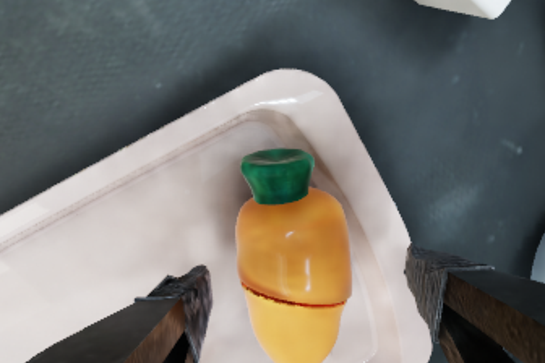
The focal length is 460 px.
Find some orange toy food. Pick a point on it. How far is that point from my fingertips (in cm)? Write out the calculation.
Where the fingertips would meet: pixel (306, 263), depth ≈ 14.9 cm
Orange toy food: pixel (281, 242), depth ≈ 12.4 cm
Forward = object depth − fingertip depth = 12.4 − 14.9 = -2.5 cm
Right of the fingertips ≈ -0.8 cm
Down from the fingertips ≈ -0.7 cm
Straight-line distance = √(forward² + right² + down²) = √((-2.5)² + (-0.8)² + (-0.7)²) = 2.7 cm
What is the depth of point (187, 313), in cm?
12.3
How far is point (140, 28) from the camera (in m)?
0.120
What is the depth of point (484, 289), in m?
0.103
